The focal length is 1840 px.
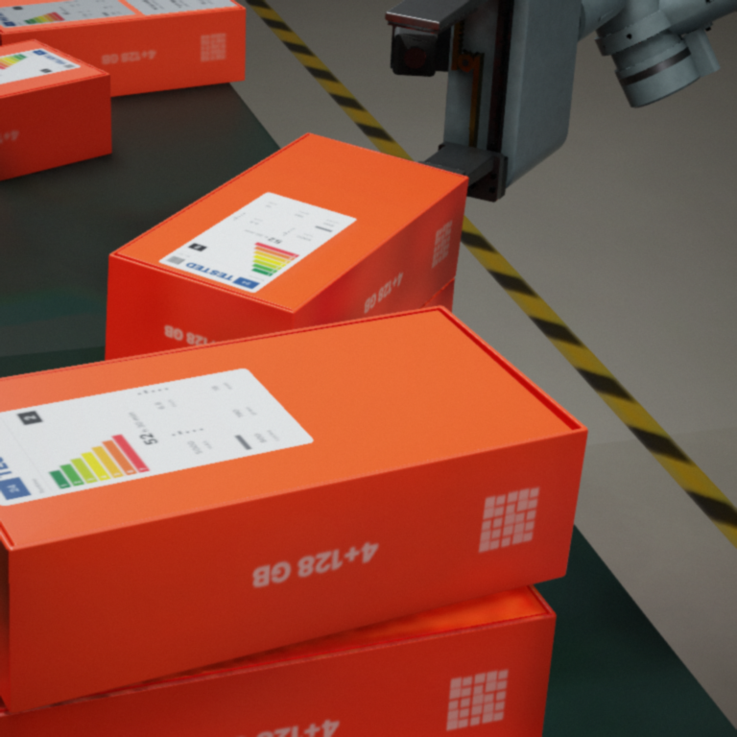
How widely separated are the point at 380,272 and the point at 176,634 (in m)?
0.337

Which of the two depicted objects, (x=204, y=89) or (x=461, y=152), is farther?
(x=204, y=89)

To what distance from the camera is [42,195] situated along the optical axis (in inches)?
44.83

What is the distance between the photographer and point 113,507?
502 millimetres

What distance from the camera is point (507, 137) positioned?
3.389 ft

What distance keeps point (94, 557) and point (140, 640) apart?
3.4 cm

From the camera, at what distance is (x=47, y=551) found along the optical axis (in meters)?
0.484

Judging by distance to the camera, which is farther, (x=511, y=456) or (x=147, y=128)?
(x=147, y=128)

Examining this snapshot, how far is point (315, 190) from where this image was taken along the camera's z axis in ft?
2.842

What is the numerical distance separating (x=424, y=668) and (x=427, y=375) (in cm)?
9.2

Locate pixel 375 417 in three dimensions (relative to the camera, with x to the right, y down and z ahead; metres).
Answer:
(0.002, 0.015, 0.557)

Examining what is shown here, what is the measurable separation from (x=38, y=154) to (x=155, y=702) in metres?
0.697

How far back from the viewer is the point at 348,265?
2.618ft

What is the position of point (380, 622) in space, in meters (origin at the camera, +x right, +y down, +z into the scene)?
(0.004, 0.077, 0.557)

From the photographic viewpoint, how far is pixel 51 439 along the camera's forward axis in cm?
52.9

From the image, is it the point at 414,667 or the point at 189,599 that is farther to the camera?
the point at 414,667

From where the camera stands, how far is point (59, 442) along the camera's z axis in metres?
0.528
